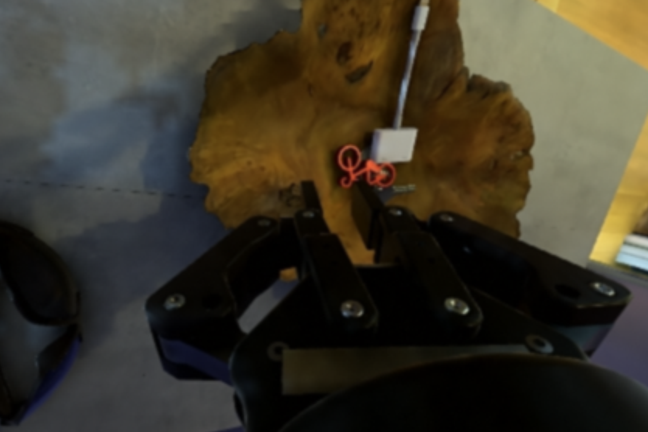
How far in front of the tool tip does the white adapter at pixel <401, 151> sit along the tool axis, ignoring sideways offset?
0.093 meters.
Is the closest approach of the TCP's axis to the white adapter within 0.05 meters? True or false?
False.
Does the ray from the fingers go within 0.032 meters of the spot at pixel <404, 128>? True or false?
False.
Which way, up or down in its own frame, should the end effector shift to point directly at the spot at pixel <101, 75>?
Up.
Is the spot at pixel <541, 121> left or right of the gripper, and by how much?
Right 0.272 meters.
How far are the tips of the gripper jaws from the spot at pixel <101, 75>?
0.155 meters.
